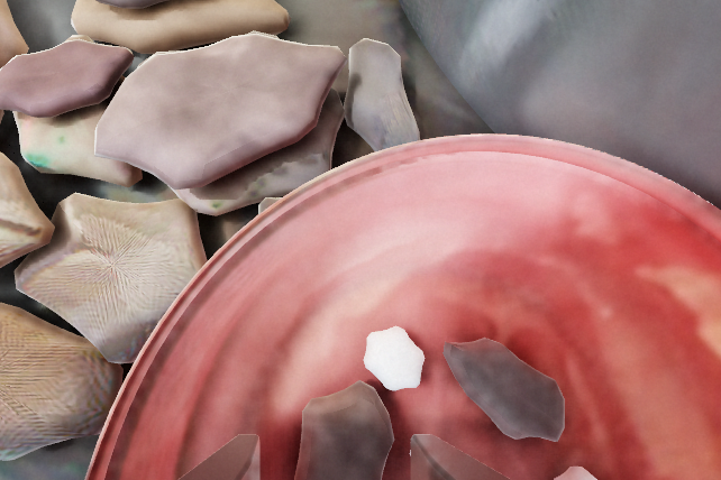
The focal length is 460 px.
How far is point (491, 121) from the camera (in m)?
0.133
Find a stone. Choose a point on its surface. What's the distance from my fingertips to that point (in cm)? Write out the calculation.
Where the fingertips would meet: pixel (335, 463), depth ≈ 9.0 cm
Stone: pixel (359, 454), depth ≈ 9.7 cm
Forward = object depth - fingertip depth = 9.7 - 9.0 = 0.7 cm
Right of the fingertips ≈ 0.6 cm
Down from the fingertips ≈ 0.2 cm
Straight-line distance = √(forward² + right² + down²) = √(0.7² + 0.6² + 0.2²) = 0.9 cm
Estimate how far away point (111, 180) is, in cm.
11.2
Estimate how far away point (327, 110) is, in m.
0.118
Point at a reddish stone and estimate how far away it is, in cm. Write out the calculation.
Position in the image: (49, 89)
Edges: (51, 48), (69, 110)
Size in pixels = √((69 - 51)² + (110 - 48)²) = 65 px
Real size ≈ 1.5 cm
Depth = focal length × real size / size in pixels = 460 × 1.5 / 65 = 10.6 cm
